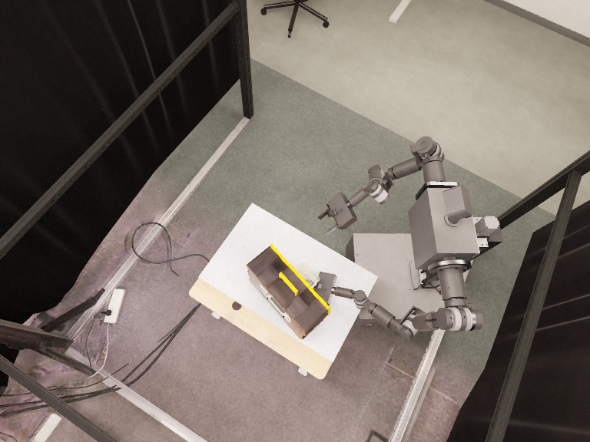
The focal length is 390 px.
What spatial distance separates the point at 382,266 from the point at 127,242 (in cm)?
174.2

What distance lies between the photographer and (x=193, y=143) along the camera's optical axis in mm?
3046

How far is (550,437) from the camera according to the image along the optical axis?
1.56 meters

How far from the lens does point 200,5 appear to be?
2.33m

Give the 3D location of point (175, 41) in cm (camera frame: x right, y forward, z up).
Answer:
(-72.1, 234.7, 108.2)

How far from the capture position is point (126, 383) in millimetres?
2370

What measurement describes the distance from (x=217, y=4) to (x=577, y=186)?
2.31 meters

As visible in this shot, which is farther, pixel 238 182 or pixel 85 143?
pixel 238 182

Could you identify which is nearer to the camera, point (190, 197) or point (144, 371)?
point (144, 371)

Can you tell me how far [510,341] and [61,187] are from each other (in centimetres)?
256.1

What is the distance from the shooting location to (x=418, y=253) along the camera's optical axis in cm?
171.7

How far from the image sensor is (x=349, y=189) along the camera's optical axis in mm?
2969

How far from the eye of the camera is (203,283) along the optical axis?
2.02m

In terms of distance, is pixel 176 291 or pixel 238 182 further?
pixel 238 182

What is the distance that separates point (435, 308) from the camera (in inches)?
91.65

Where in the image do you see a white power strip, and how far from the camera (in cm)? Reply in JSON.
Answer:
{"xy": [110, 315], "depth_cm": 248.9}

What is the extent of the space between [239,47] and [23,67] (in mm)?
1282

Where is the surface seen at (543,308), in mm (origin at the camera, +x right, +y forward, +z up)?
(1431, 2239, -502)
